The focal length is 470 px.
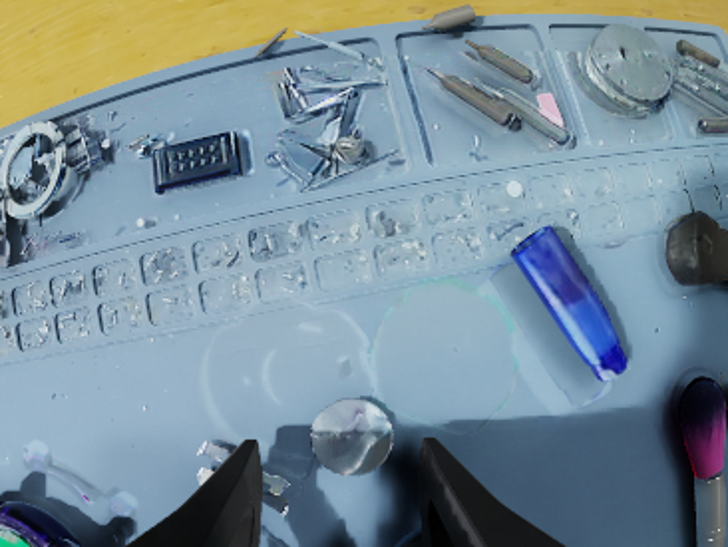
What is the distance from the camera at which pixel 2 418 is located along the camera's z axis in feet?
0.35

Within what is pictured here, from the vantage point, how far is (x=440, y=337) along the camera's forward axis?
116mm

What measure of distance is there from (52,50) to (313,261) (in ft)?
0.37

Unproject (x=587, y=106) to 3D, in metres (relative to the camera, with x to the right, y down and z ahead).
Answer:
(0.066, -0.049, 0.124)

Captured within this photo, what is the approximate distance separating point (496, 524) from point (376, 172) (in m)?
0.09

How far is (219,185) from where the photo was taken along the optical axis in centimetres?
11.6

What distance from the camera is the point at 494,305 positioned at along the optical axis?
117mm

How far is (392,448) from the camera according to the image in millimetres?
113

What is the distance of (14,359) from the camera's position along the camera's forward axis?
108mm

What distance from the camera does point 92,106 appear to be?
0.12m

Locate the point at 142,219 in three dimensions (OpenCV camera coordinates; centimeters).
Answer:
(-5.6, -1.4, 11.1)

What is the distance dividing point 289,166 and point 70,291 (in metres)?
0.07

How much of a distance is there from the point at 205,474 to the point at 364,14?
133 millimetres

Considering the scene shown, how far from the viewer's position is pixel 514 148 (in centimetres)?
12.1
